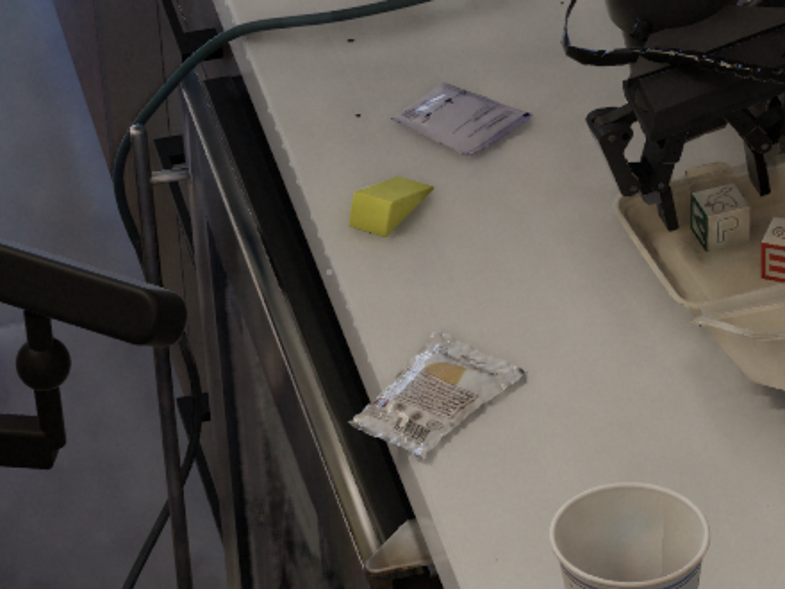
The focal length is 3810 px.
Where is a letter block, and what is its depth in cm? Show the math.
Location: (714, 229)
Opposite edges: (713, 187), (727, 247)
Span in pixels = sqrt((727 - 713)^2 + (247 - 187)^2) = 62 px
True span ≈ 4.1 cm
Distance = focal length * true span / span in pixels = 3810 * 4.1 / 62 = 252.0 cm
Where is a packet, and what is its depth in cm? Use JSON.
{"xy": [455, 370], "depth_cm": 243.7}
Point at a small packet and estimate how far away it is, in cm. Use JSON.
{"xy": [462, 131], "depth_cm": 266.0}
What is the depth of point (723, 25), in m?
2.368
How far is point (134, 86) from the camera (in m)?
3.633
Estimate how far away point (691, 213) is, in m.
2.550
